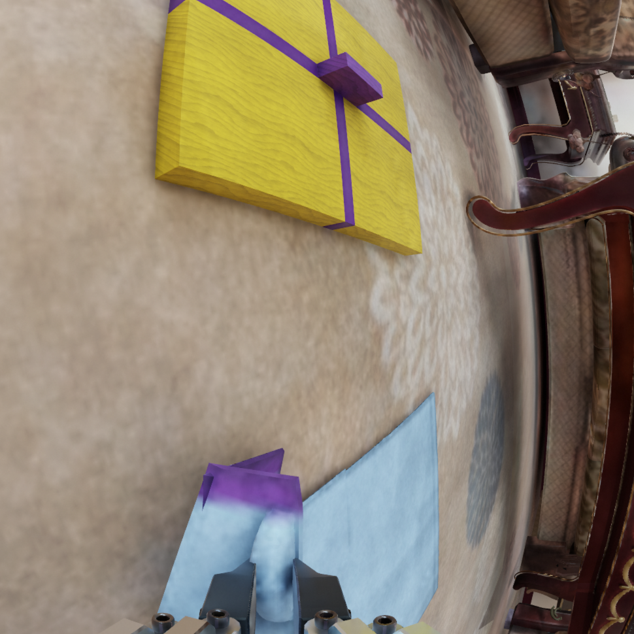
**Question:** The lid at (312, 72) — how far ahead of the fingertips along the approach axis?
Options: 2 cm | 1 cm | 4 cm | 7 cm
**Answer:** 7 cm

**Question:** Tell me whether the lid at (312, 72) is left or right of the end effector.
Options: left | right
**Answer:** right

**Question:** Homework: in the wrist camera image, how far above or below the gripper axis is the lid at (312, 72)?
Options: 29 cm down | 29 cm up
**Answer:** 29 cm up

